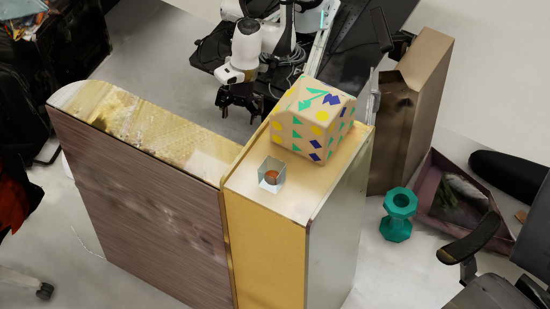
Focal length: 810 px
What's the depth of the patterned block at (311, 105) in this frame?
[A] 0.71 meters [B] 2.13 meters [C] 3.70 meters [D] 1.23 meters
B
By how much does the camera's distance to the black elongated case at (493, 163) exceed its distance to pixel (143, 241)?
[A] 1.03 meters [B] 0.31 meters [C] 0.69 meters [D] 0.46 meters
D
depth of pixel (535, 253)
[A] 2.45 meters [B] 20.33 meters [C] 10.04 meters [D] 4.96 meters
A
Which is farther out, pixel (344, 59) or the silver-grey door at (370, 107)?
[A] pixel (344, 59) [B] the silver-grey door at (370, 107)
A
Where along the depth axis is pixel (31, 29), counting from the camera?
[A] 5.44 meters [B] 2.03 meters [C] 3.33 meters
C
